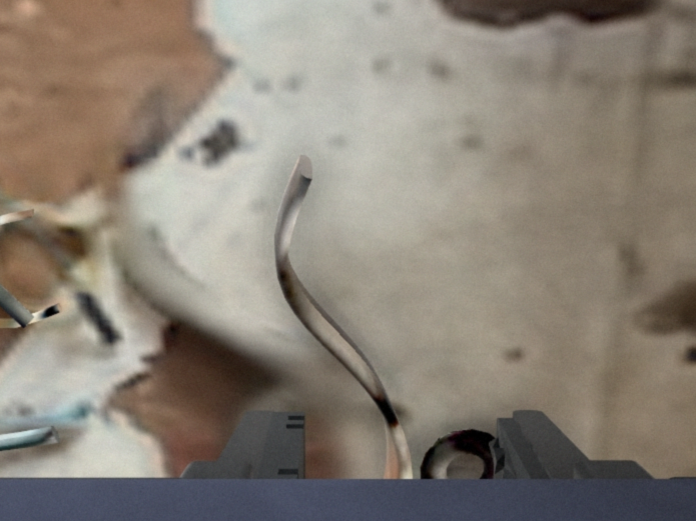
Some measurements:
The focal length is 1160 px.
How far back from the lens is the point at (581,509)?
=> 59 millimeters.
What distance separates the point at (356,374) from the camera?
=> 162 millimeters.
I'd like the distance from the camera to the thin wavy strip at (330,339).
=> 160 millimeters.
